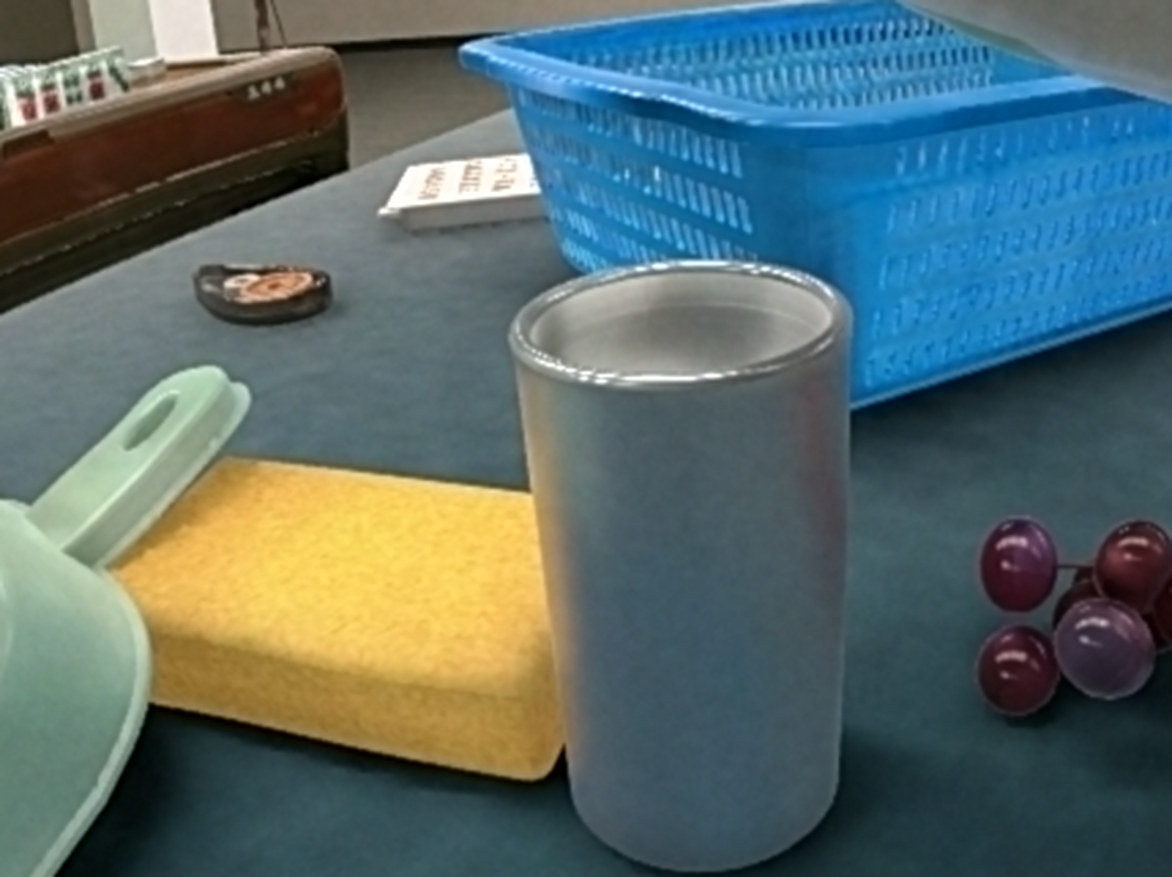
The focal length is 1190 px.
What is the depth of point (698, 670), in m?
0.183
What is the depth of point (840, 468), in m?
0.183
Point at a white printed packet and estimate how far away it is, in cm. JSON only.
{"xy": [493, 189], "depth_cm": 61.8}
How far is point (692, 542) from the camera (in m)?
0.173
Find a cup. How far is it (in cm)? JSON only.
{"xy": [744, 441], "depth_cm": 16.7}
